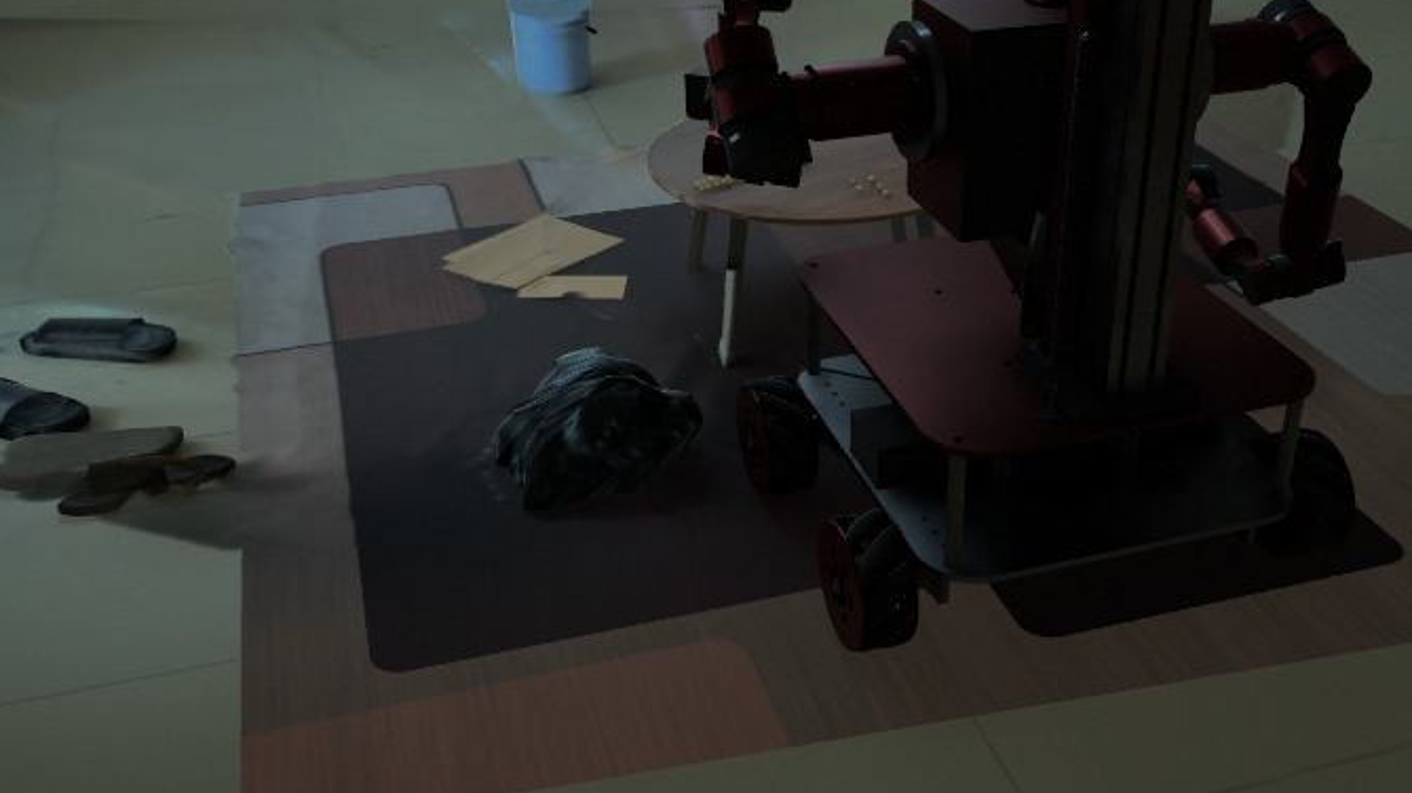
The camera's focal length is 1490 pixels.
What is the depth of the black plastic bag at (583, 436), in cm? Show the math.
Real size ≈ 27.3 cm
Endpoints: (523, 491), (651, 375)
Size in the image = √((651 - 523)² + (491 - 375)²) = 173 px
Depth = focal length × real size / size in the image = 1490 × 27.3 / 173 = 235.1 cm
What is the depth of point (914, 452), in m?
1.976
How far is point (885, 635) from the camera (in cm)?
184.4
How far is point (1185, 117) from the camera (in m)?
1.656
